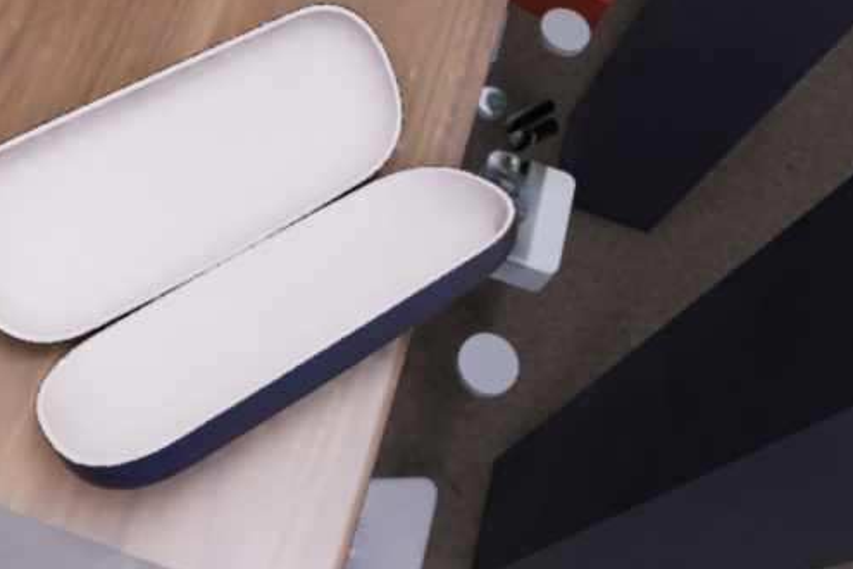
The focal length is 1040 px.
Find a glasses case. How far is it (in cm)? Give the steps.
Position in the image: (271, 145)
Edges: (30, 342), (403, 119)
Span in pixels = √((403 − 30)² + (342 − 119)²) = 435 px
Real span ≈ 15.1 cm
Distance from the camera = focal length × real span ÷ span in pixels = 1040 × 15.1 ÷ 435 = 36.1 cm
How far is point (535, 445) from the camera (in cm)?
106.6
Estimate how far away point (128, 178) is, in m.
0.355
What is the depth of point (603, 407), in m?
0.887
